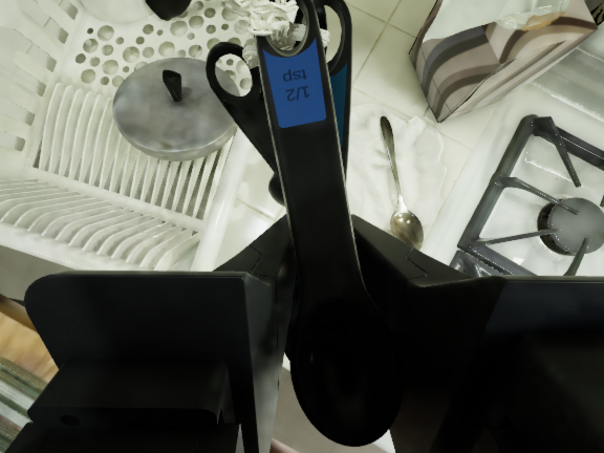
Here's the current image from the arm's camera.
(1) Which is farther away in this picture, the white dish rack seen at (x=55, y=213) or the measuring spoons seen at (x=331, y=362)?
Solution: the white dish rack
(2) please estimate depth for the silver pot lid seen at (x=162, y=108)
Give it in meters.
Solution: 0.351 metres
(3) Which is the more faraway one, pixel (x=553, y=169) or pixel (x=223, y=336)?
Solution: pixel (x=553, y=169)
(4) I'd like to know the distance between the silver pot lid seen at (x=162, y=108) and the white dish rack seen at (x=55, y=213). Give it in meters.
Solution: 0.167 metres
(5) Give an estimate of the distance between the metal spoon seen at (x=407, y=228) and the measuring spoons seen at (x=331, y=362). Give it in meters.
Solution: 0.360 metres
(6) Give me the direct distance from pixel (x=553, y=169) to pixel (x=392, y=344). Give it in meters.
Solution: 0.544 metres
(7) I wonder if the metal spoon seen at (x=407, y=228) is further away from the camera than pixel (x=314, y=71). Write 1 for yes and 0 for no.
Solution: 1
